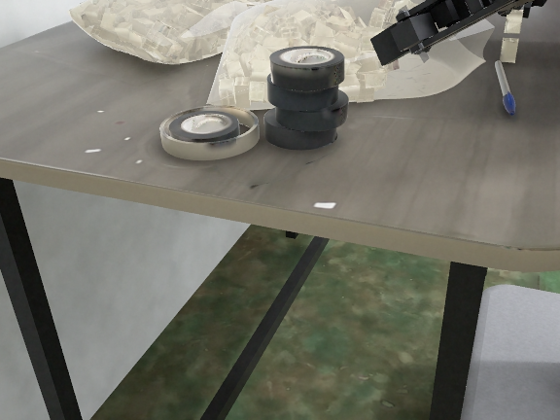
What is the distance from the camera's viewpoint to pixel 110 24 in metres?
0.722

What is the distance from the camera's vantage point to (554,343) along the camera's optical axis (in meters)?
1.013

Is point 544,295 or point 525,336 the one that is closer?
point 525,336

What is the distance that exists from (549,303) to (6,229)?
2.970 feet

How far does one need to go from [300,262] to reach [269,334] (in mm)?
227

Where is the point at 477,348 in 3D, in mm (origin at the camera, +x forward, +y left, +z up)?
(1013, -330, -231)

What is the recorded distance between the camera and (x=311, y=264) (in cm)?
138.6

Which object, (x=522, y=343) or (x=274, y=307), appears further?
(x=274, y=307)

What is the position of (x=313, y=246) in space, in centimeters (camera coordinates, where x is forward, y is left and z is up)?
(142.3, -7.8, -8.5)

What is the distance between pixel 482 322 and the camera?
1066 mm

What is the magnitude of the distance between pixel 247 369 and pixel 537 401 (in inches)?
19.13

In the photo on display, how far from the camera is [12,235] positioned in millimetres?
742

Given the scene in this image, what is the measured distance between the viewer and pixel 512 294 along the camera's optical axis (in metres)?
1.127

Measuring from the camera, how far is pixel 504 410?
899mm

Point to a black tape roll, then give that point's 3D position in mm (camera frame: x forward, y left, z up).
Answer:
[179, 129], at (512, 84, 67)

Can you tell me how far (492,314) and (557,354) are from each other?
0.419ft

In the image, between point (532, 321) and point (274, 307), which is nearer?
point (532, 321)

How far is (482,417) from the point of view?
890 mm
